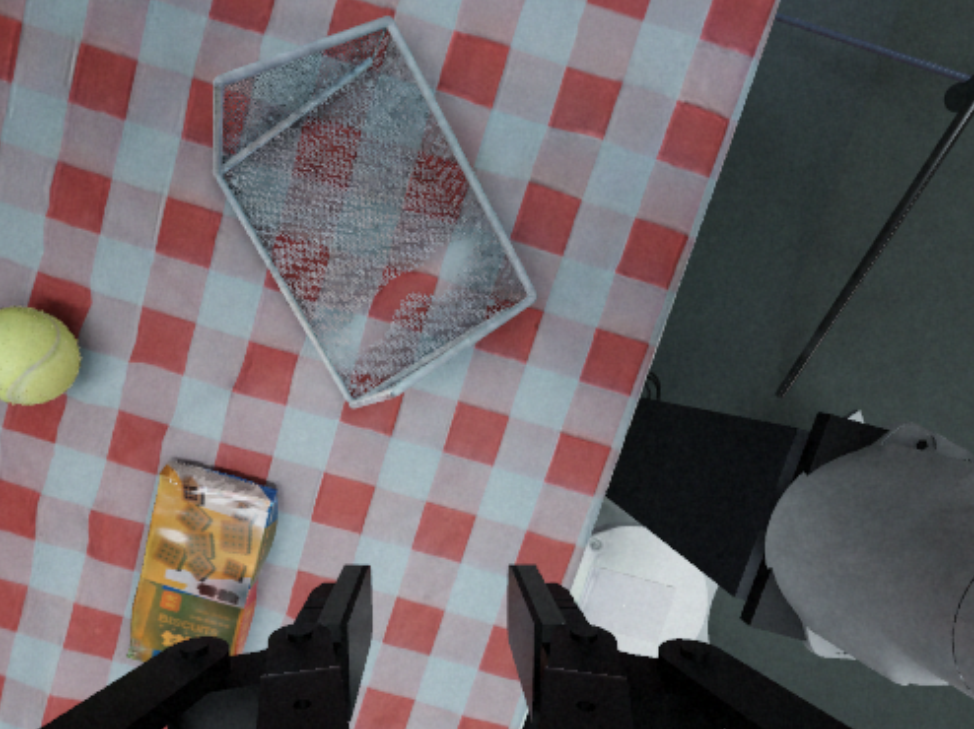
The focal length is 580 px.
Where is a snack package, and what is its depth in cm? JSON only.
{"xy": [190, 548], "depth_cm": 42.7}
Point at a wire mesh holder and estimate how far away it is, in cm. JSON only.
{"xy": [344, 81], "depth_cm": 39.2}
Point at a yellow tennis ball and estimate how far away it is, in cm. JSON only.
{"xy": [0, 345], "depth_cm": 36.5}
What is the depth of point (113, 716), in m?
0.087
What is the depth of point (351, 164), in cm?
40.8
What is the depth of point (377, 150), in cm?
40.5
